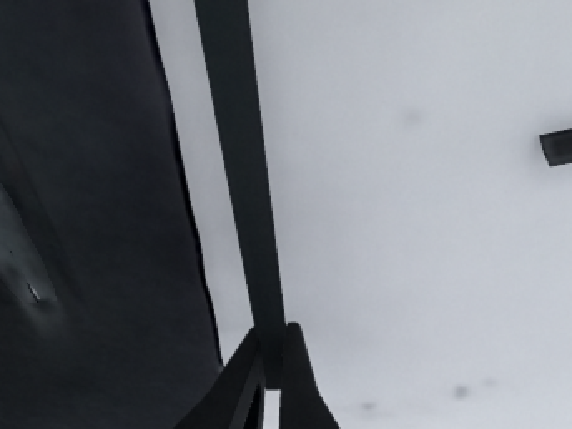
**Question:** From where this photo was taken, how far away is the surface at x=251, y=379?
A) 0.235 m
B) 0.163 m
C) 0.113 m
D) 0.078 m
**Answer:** C) 0.113 m

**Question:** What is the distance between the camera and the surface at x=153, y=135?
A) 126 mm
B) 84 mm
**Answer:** A) 126 mm

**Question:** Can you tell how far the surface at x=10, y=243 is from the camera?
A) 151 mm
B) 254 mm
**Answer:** A) 151 mm

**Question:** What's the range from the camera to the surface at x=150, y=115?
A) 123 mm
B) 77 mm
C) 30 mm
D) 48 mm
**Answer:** A) 123 mm

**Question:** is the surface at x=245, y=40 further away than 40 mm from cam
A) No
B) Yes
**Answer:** B) Yes

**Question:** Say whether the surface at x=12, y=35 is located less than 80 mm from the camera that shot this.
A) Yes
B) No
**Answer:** B) No

